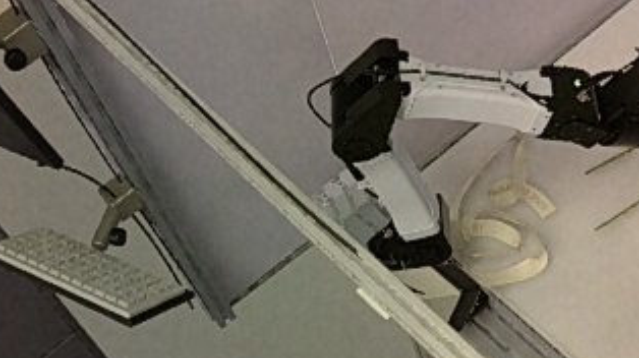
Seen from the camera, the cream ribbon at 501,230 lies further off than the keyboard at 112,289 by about 0.36 meters.
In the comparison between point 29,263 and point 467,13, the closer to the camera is point 29,263.
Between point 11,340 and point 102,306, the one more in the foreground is point 102,306.
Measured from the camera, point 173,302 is 1.43 meters away.
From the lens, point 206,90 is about 1.56 meters away.
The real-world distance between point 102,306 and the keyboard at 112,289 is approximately 0.03 meters.
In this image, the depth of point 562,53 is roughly 1.95 meters.
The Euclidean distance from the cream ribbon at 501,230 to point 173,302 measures 0.56 meters.
